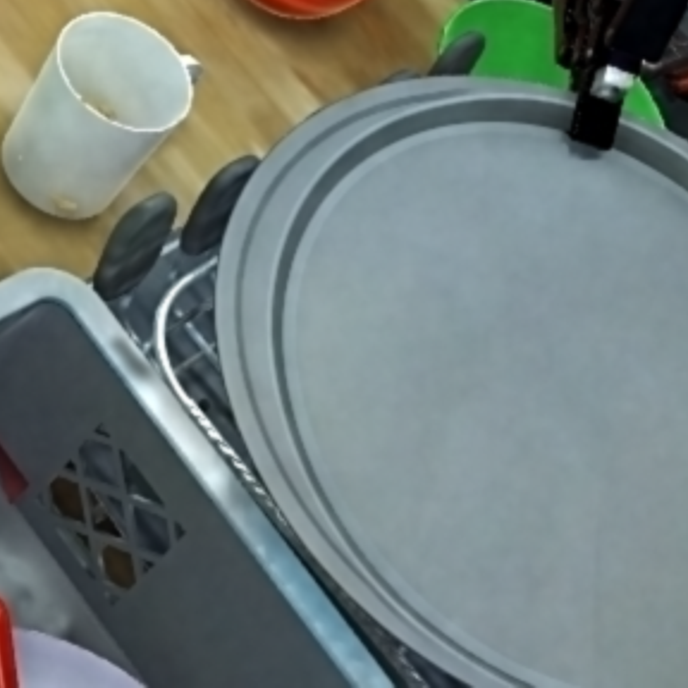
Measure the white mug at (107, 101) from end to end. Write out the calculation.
True span ≈ 10.6 cm
Edges: (48, 212), (149, 26)
Apparent span = √((149 - 48)² + (212 - 26)²) = 212 px
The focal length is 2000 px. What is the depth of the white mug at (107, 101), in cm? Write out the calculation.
Distance from the camera = focal length × true span / apparent span = 2000 × 10.6 / 212 = 100.0 cm
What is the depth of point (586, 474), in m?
0.882
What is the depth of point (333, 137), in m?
0.918
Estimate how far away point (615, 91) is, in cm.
98.5
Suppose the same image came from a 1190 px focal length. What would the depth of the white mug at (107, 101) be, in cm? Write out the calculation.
Distance from the camera = focal length × true span / apparent span = 1190 × 10.6 / 212 = 59.5 cm
